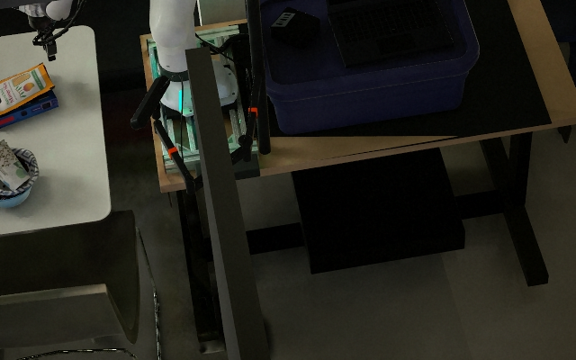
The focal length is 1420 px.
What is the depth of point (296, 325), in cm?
446.5
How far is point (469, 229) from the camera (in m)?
4.674
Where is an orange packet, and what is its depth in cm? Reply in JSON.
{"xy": [16, 94], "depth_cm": 402.1}
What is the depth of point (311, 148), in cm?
395.0
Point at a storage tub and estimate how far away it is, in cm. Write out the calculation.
Pixel: (333, 110)
Endpoints: (276, 114), (463, 88)
Apparent span = sqrt((463 - 276)**2 + (114 - 88)**2) = 189 px
Real span ~ 52.5 cm
Depth = focal length * real span / apparent span = 1420 * 52.5 / 189 = 394.4 cm
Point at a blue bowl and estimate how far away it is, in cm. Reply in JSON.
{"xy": [13, 203], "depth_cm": 382.5}
